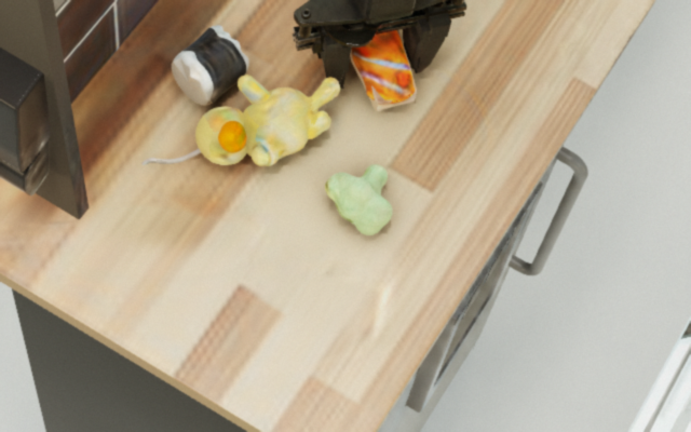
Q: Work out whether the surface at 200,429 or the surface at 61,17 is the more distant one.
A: the surface at 200,429
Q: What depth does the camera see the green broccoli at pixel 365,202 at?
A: ~85.6 cm
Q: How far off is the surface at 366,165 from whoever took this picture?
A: ~89.5 cm
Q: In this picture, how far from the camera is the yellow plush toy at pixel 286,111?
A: ~86.9 cm
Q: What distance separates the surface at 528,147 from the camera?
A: ~91.0 cm
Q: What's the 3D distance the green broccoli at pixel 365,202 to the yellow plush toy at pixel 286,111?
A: ~6.7 cm
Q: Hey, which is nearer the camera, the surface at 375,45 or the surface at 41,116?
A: the surface at 41,116
